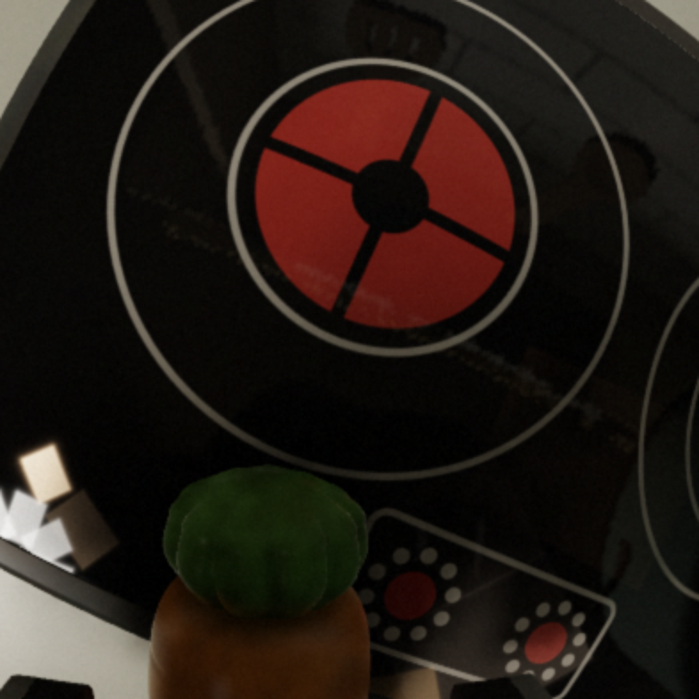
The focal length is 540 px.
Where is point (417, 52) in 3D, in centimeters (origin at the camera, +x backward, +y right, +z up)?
(-10.3, 1.6, 6.2)

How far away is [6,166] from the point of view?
9.2cm

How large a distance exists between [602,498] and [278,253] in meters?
0.08

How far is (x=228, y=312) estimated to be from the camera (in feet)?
0.32

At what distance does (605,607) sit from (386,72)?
12.5cm

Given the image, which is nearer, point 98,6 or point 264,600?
point 264,600

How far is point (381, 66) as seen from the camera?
102 mm

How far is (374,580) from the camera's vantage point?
0.329 feet

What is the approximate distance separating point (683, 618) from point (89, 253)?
16.2 centimetres

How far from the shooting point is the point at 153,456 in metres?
0.10

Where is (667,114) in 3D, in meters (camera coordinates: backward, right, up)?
(-0.111, 0.079, 0.059)

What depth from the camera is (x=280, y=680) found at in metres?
0.06

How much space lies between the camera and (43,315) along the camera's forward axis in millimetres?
93

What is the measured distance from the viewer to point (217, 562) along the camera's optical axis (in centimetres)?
6.3

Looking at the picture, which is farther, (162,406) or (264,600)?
(162,406)

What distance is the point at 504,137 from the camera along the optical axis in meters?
0.10

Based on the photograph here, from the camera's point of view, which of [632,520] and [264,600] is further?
[632,520]

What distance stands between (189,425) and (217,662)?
1.81 inches

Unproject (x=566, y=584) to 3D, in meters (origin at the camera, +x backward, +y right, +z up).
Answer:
(-0.106, 0.050, -0.049)

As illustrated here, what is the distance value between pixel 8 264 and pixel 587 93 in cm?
12.9

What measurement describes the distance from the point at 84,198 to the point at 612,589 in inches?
5.54
